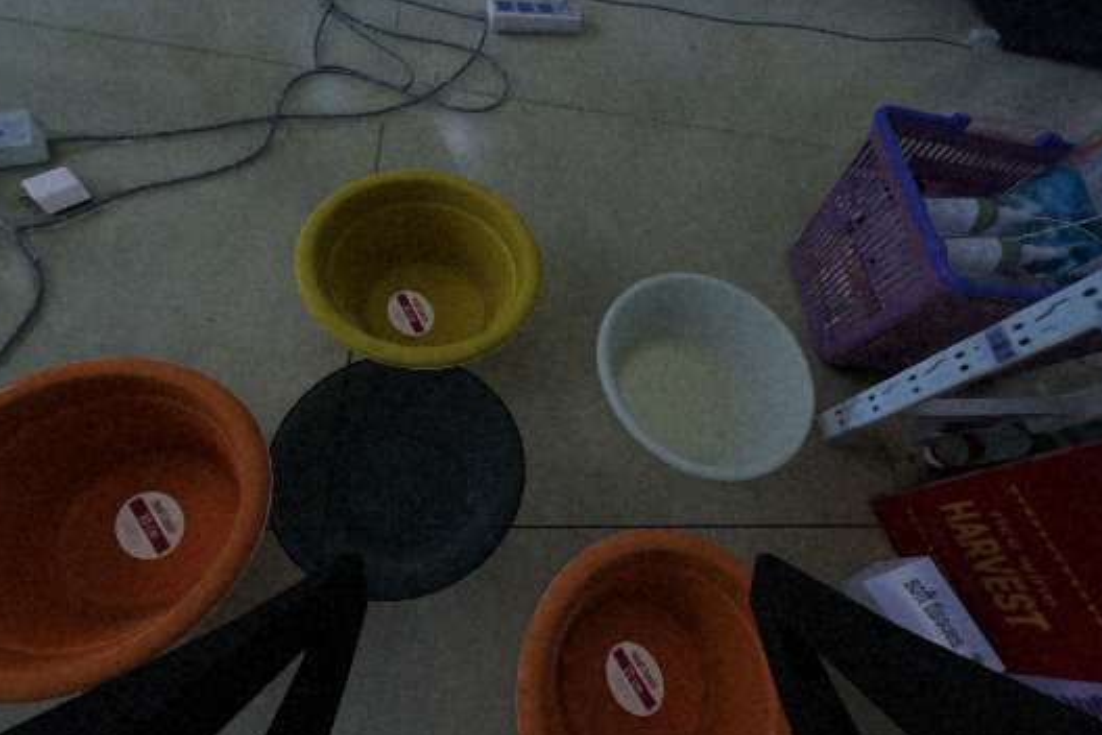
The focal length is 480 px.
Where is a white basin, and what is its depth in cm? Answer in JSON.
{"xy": [727, 387], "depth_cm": 72.6}
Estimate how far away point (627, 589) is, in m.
0.578
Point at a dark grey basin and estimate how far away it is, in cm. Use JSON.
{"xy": [391, 470], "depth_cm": 59.2}
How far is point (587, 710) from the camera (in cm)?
52.5
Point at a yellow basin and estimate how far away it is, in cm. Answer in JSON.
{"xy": [380, 243], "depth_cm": 68.0}
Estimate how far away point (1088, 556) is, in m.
0.477
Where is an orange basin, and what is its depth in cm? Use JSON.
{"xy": [84, 558], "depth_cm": 50.0}
